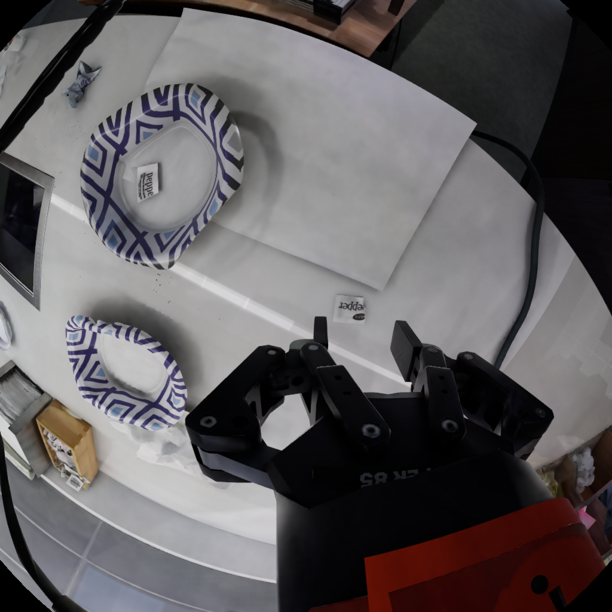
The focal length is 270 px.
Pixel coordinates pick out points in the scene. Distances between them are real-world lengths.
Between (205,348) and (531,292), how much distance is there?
339mm

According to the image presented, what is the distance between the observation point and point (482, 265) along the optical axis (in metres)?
0.218

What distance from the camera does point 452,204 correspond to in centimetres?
20.0

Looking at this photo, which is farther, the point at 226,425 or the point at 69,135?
the point at 69,135

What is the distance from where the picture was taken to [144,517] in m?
0.367

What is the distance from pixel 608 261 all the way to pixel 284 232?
2.780 ft

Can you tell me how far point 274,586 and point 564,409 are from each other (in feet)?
2.171

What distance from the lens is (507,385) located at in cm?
9.2

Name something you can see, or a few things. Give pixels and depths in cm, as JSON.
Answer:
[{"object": "crumpled wrapper", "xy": [73, 103], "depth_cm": 15.2}, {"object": "power cord", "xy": [532, 282], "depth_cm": 20.9}, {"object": "white paper sheet", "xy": [311, 183], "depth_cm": 20.0}, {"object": "purple patterned paper bowl", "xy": [132, 386], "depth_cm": 27.4}, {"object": "small pepper packet", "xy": [343, 304], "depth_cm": 23.4}]

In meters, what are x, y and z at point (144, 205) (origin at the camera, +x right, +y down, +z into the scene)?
(-0.145, -0.090, 0.206)

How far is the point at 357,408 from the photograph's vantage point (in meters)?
0.079

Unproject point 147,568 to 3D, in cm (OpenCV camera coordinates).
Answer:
(-29.8, 49.4, 28.0)

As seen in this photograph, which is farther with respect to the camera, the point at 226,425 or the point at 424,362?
the point at 424,362

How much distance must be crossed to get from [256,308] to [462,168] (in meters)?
0.221

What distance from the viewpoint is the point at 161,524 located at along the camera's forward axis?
1.229 feet

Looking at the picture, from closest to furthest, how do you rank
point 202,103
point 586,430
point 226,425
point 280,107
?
point 226,425, point 202,103, point 280,107, point 586,430

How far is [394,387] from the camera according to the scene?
0.881 feet

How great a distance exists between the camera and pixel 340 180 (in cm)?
19.8
